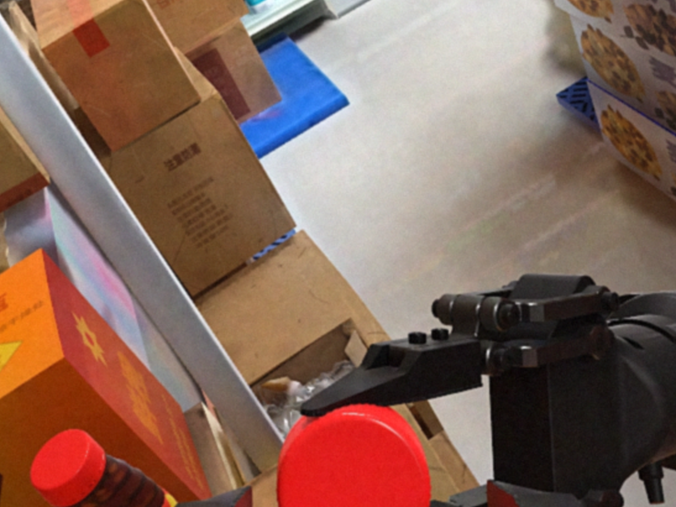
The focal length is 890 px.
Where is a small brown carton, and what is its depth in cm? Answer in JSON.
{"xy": [100, 37], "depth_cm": 148.6}
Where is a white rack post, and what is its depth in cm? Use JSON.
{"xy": [116, 224], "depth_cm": 84.8}
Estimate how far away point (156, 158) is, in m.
1.614
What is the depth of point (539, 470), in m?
0.280
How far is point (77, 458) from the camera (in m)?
0.498
